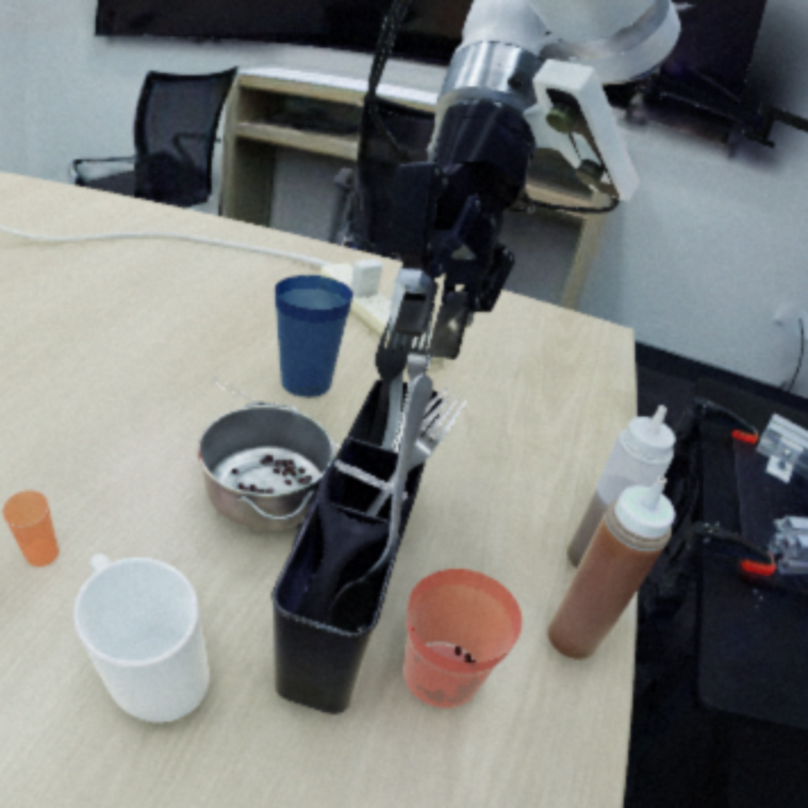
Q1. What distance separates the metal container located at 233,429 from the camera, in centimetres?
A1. About 53.8 cm

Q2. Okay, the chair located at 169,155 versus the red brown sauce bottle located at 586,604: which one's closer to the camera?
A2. The red brown sauce bottle

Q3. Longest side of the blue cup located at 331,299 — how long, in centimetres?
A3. About 13.6 cm

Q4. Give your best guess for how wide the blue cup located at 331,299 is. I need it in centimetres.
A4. About 7.1 cm

